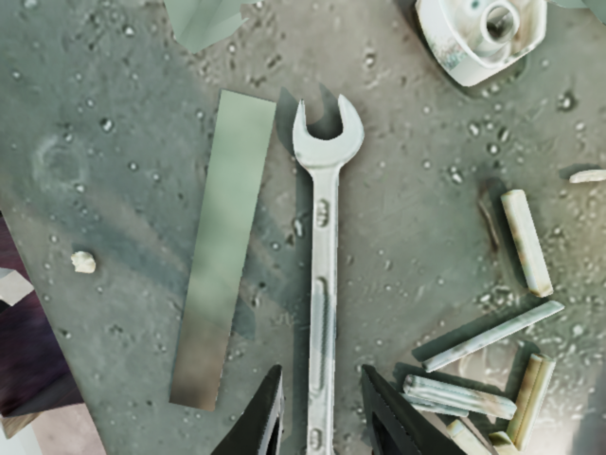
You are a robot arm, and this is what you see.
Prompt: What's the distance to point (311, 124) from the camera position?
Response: 76 mm

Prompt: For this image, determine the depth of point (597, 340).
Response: 87 mm

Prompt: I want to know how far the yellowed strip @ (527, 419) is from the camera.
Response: 87 mm

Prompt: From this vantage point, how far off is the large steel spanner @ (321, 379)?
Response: 82 mm

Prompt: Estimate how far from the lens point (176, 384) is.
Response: 89 mm

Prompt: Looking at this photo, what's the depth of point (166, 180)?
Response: 79 mm

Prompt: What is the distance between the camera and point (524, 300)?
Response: 85 mm

